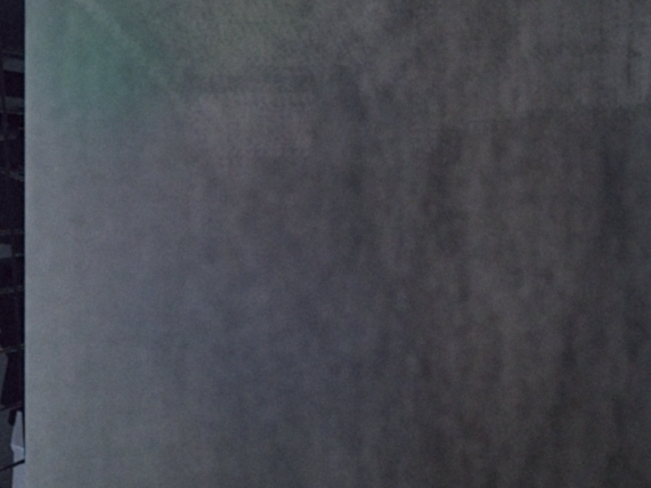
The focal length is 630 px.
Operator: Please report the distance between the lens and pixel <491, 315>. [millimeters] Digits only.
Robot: 47
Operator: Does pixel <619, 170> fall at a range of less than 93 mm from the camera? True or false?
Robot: true
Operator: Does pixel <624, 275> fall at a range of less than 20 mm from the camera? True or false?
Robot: false
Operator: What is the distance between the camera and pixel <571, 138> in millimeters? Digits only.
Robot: 48
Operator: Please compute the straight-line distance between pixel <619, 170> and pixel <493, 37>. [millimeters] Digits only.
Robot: 16
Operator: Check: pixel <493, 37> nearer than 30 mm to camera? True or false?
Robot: false
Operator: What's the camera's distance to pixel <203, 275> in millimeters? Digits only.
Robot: 48
